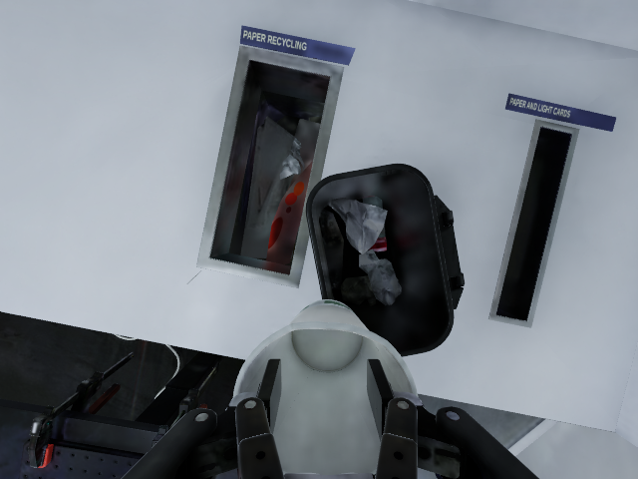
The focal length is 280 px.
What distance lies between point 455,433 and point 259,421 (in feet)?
0.242

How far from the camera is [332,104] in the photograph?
0.428m

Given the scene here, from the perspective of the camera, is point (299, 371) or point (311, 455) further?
point (299, 371)

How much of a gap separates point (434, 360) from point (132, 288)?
495mm

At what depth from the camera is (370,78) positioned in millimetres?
429

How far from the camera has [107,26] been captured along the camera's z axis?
423mm

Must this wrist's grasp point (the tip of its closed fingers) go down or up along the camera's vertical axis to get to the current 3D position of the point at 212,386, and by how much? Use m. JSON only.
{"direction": "down", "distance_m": 0.616}

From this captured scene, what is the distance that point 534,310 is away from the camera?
0.442 meters

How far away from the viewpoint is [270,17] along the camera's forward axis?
0.425 meters

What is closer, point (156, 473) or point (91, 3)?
point (156, 473)

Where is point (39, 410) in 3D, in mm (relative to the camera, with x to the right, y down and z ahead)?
(-509, 311, 505)

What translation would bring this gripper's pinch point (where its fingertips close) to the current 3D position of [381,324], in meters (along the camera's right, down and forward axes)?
(0.075, 0.027, 0.182)

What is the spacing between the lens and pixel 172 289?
43.9 centimetres

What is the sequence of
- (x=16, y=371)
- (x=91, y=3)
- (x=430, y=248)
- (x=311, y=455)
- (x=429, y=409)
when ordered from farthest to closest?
(x=16, y=371) > (x=429, y=409) > (x=91, y=3) > (x=430, y=248) > (x=311, y=455)

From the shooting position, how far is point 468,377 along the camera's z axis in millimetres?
447

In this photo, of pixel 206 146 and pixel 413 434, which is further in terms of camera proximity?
pixel 206 146

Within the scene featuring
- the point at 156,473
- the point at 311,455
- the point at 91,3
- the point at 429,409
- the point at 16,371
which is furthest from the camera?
the point at 16,371

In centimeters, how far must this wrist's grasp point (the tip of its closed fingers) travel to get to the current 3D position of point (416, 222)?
20.8

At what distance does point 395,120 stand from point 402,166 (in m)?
0.201

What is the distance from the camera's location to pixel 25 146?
1.408ft

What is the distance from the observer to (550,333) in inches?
17.55

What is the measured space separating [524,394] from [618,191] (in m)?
0.356

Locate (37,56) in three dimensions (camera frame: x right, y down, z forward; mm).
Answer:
(-431, -280, 424)

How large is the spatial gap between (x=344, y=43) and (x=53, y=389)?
73.16 inches

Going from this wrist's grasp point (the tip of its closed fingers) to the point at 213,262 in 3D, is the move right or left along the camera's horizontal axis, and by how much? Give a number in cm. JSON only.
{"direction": "left", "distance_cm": 16.9}

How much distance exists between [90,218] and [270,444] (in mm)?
494

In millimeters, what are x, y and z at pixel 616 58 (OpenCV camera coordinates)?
(462, -281, 430)
